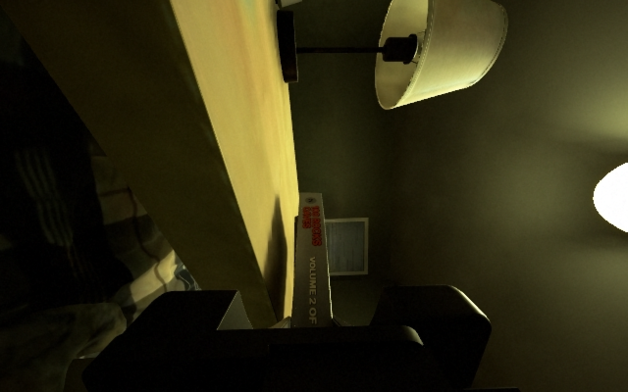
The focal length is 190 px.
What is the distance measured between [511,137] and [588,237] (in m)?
0.67

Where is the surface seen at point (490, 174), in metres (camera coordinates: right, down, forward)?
(1.292, -0.155, 1.424)

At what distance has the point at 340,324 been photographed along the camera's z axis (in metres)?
0.11

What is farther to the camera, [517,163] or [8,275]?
[517,163]

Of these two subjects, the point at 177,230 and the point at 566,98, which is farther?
the point at 566,98

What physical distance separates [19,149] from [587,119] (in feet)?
6.21

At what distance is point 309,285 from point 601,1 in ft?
5.73

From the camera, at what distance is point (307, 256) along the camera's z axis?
0.555 feet

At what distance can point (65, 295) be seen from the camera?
33.1cm

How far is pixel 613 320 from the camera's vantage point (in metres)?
0.86

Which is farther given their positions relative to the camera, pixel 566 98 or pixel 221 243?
pixel 566 98

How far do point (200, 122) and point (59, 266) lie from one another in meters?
0.48

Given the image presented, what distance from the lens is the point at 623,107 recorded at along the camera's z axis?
0.81 m

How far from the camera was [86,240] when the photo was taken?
1.293ft

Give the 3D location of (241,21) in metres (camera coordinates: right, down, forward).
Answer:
(-0.049, -0.119, 0.131)

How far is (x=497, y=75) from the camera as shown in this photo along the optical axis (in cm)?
134.4

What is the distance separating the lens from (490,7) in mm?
336
